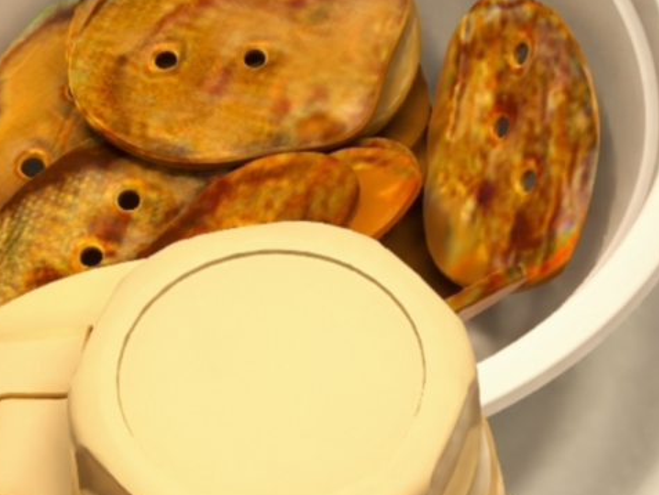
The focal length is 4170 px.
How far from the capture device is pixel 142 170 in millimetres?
716

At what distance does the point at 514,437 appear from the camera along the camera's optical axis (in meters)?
0.71

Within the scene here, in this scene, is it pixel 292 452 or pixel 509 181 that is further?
pixel 509 181

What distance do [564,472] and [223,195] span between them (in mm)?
75

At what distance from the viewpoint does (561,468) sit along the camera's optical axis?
2.332 ft

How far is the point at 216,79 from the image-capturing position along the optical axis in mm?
720

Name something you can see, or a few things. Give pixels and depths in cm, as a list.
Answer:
- orange-brown snack (467,163): 72.1 cm

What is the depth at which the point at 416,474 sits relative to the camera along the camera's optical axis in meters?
0.40

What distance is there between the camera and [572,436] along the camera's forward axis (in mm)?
715

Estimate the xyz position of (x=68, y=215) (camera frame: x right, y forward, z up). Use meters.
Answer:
(-0.045, 0.715, 0.006)

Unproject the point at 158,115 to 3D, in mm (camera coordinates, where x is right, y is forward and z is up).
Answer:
(-29, 716, 23)

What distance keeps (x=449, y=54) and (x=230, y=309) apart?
324 millimetres

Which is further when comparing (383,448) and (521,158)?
(521,158)

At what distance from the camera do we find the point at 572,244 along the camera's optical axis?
692 mm

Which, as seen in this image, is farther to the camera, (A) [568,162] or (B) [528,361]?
(A) [568,162]

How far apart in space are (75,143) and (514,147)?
78 mm

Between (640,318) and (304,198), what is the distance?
6.7 centimetres

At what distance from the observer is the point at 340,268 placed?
0.42 metres
